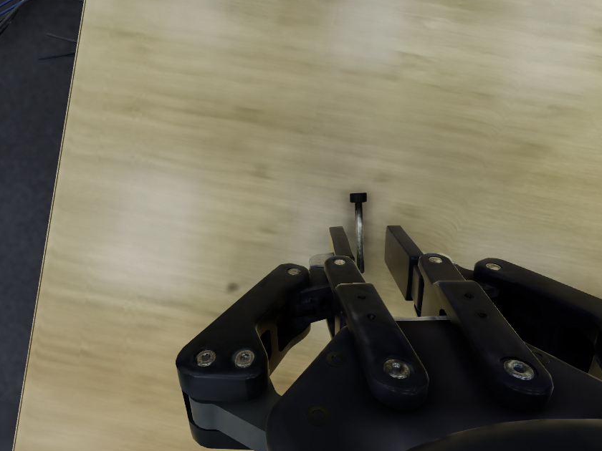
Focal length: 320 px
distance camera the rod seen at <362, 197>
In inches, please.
7 inches

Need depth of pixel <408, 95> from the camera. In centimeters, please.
19 centimeters

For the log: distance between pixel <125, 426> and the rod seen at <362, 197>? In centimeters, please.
20 centimeters

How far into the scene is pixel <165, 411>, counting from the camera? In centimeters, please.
20 centimeters

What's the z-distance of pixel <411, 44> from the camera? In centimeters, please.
19 centimeters

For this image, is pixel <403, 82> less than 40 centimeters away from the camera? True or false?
true

